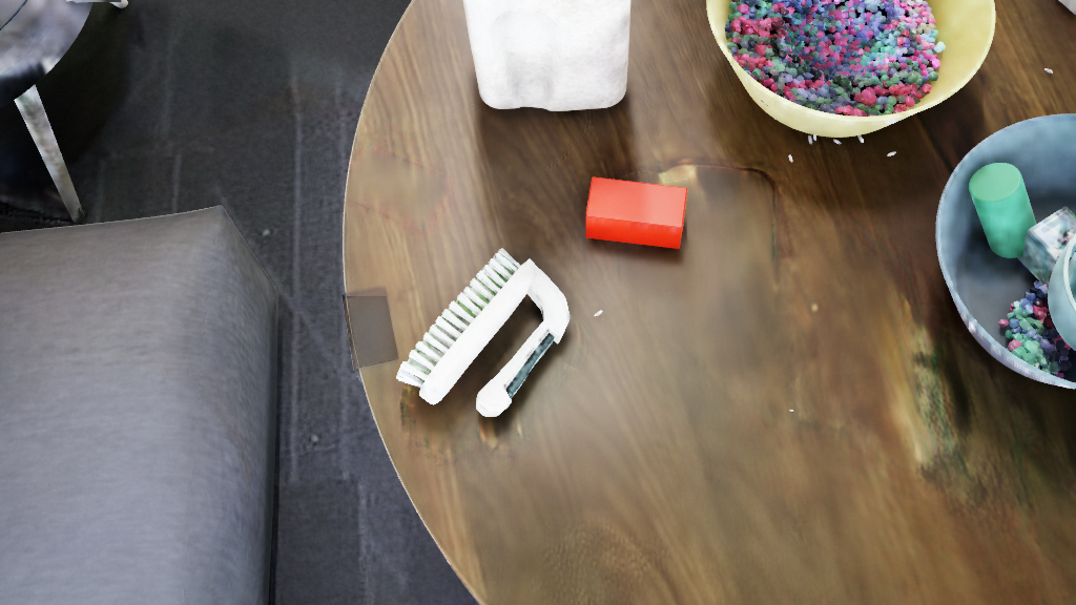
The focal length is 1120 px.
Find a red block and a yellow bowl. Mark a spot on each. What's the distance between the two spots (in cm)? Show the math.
Red block: at (628, 203), depth: about 68.8 cm
Yellow bowl: at (965, 54), depth: about 69.8 cm
Difference in the image plane: about 23.0 cm
Depth difference = 69.8 - 68.8 = 1.0 cm
Total distance = sqrt(difference in the image plane^2 + depth difference^2) = sqrt(23.0^2 + 1.0^2) = 23.0 cm
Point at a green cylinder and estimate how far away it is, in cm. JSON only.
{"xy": [1000, 199], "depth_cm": 63.9}
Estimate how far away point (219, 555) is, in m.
1.44
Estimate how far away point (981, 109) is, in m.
0.74
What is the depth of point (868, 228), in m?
0.71
